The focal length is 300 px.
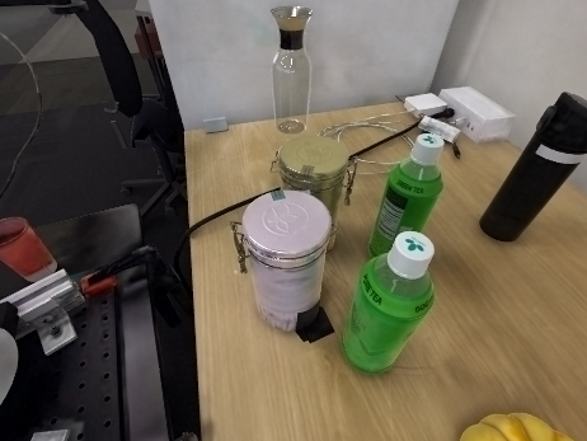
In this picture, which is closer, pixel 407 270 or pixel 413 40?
pixel 407 270

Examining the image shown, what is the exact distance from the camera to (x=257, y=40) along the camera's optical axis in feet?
2.250

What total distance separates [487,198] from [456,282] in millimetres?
225

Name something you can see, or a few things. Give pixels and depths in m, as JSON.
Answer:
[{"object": "green bottle", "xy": [380, 333], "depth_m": 0.282}, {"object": "black tumbler", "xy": [550, 167], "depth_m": 0.401}, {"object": "pale pink canister", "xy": [286, 300], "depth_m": 0.342}, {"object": "metal canister", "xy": [308, 167], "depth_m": 0.369}, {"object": "red cup", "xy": [29, 264], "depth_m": 0.417}]

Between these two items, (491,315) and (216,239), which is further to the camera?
(216,239)

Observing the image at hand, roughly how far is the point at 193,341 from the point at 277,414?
3.012ft

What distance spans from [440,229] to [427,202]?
0.627 feet

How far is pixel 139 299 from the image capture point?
42.7 centimetres

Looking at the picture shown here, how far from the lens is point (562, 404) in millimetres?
345

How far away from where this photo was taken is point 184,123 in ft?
2.555

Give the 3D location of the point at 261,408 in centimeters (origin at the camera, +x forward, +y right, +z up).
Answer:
(33.9, -3.7, -21.1)

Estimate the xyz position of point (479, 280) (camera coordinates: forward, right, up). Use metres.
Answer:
(0.457, 0.278, -0.090)

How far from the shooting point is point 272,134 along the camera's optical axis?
0.743 metres

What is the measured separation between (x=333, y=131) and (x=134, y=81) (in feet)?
2.471

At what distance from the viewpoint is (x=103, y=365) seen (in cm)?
35.2

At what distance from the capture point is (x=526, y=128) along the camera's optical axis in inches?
30.18

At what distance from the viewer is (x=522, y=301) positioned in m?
0.433

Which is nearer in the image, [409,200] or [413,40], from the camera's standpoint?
[409,200]
